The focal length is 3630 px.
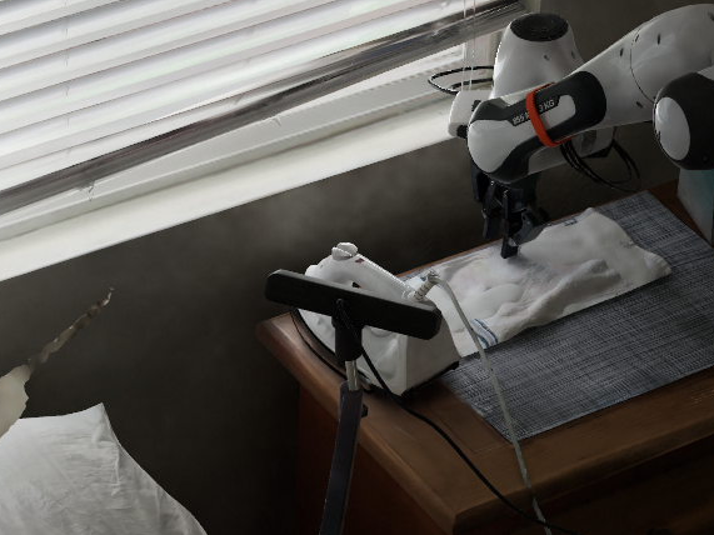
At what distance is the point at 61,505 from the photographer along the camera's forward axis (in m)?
4.012

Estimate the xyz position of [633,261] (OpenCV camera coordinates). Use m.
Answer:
(0.340, -0.007, 4.470)

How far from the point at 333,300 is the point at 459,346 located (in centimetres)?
77.6

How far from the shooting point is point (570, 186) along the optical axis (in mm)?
4658

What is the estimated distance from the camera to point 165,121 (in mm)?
4261

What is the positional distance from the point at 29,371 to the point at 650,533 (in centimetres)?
98.0

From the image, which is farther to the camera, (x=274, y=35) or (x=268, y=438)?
(x=268, y=438)

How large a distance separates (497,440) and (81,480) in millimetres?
492

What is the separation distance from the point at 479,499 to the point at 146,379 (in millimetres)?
525

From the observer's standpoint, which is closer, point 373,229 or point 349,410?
point 349,410

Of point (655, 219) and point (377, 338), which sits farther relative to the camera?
point (655, 219)

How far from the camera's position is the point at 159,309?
14.366ft

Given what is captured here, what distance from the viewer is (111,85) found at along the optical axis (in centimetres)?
420.4

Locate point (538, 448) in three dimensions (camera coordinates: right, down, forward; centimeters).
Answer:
(20.9, 20.8, 418.7)

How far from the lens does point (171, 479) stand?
4.552 meters

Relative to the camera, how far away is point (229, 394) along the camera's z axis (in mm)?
4525

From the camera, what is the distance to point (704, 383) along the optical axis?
169.22 inches
